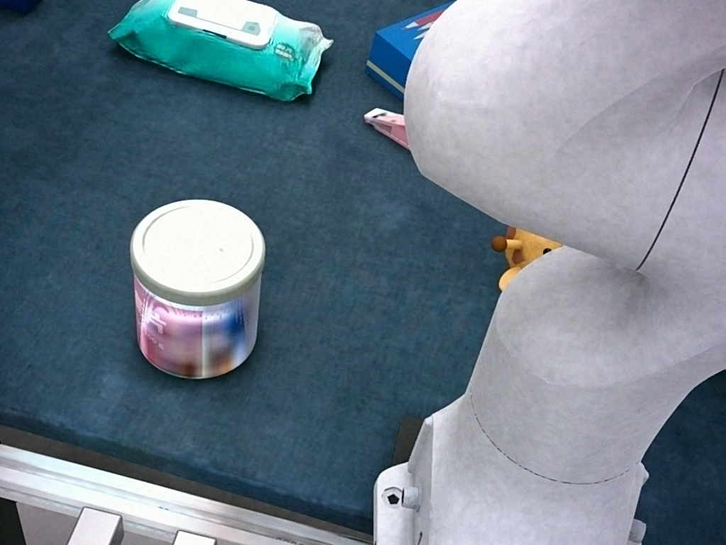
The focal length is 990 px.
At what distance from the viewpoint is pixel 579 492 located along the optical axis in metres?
0.56

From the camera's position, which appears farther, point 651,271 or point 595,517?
point 595,517

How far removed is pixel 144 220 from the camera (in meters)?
0.71

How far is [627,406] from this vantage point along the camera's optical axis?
49.3cm

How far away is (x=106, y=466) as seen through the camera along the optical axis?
1.52 metres

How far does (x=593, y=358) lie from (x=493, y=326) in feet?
0.23

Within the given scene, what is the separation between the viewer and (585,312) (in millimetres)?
498

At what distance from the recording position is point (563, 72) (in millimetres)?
380

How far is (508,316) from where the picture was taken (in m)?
0.52

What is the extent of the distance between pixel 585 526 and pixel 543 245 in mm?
273

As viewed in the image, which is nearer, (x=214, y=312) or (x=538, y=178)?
(x=538, y=178)

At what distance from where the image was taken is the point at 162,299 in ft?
2.25

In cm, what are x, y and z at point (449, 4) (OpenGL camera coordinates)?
(9.3, 28.9, -106.2)

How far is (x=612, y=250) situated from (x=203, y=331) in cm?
35.9

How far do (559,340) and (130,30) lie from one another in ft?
2.15

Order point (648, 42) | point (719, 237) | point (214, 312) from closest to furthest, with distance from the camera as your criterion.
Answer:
point (648, 42), point (719, 237), point (214, 312)

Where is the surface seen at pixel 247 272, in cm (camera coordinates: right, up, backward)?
(-8.1, 0.0, -69.2)
